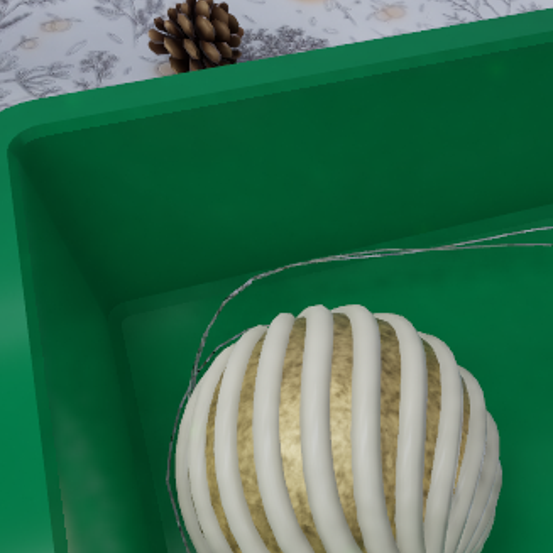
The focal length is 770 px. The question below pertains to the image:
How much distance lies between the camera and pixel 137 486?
177mm

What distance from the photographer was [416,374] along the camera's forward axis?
0.13 m

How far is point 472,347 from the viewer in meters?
0.20

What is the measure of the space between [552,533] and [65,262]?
127 mm

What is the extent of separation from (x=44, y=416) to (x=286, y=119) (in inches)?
3.65

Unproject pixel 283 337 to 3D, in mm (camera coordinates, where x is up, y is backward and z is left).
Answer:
(-11, -137, -1)

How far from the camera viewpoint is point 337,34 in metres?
0.39

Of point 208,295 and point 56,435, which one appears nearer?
point 56,435

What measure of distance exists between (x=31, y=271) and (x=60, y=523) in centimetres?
5.2

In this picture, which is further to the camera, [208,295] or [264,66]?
[208,295]

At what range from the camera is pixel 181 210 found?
0.20 meters

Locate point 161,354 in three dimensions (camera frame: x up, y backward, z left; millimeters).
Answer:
(-21, -205, 30)

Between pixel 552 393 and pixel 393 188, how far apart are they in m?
0.07

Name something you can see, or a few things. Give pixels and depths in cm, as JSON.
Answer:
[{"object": "pine cone", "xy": [203, 43], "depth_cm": 34.0}]

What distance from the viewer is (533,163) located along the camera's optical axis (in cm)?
21.7

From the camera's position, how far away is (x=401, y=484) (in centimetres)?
12.0

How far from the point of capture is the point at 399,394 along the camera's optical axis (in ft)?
0.42

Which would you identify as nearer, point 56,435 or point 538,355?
point 56,435
